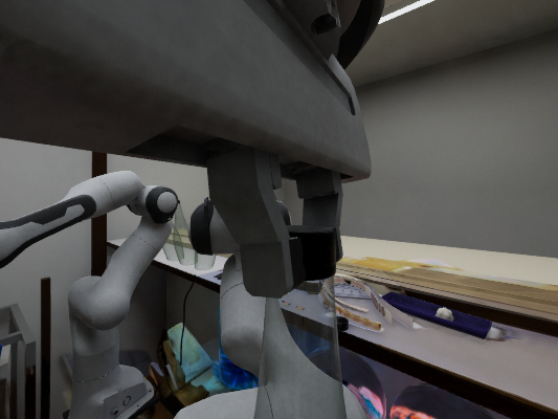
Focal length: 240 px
- Checking: how far is point (x=264, y=114) from my camera right now in centimetres?
- Somewhere near 6.1 cm.
- which one is more distant point (x=237, y=34) or point (x=312, y=25)
- Point (x=312, y=25).
- Of the two, point (x=162, y=49) and point (x=264, y=118), which is closest to the camera?
- Going with point (x=162, y=49).
